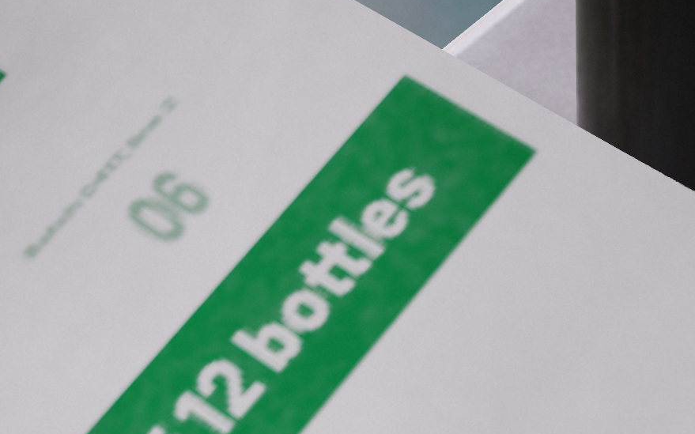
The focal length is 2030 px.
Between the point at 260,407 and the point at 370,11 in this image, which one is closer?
the point at 260,407

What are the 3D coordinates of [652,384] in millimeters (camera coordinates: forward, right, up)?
(390, 59, -32)

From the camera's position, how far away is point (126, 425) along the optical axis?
40.3 cm

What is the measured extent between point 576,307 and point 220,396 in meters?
0.072

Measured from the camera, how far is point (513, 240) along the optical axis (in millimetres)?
411

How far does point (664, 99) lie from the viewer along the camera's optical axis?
844mm

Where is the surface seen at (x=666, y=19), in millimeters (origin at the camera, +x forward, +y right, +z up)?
(800, 126, 78)

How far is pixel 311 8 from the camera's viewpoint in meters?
0.449

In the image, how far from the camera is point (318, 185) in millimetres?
425

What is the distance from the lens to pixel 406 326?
0.405 metres

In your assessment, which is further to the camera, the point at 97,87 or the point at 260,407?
the point at 97,87

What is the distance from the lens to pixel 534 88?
1.197 meters

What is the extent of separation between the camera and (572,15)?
1.223 meters

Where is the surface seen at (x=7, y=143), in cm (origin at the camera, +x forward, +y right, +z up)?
(44.2, -7.4, 1.6)

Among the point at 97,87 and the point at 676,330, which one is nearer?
the point at 676,330

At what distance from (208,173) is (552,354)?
0.085m

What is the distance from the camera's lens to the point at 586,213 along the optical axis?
0.412 meters

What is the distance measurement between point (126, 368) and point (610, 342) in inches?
3.81

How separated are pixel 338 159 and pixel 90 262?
0.184ft

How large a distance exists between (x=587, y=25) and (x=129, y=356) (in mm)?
485

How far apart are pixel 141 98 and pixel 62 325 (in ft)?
0.185
